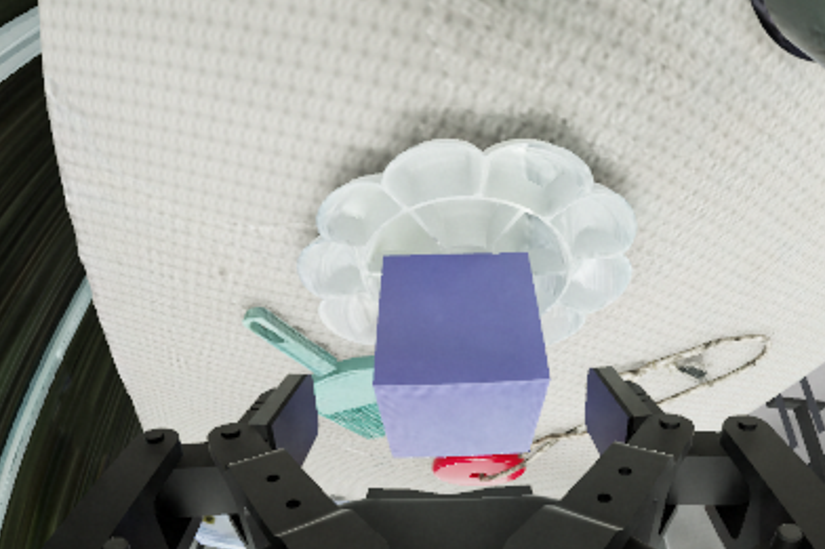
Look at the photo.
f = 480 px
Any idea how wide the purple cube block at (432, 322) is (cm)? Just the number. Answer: 6.8
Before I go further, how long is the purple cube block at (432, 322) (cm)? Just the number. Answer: 9.7
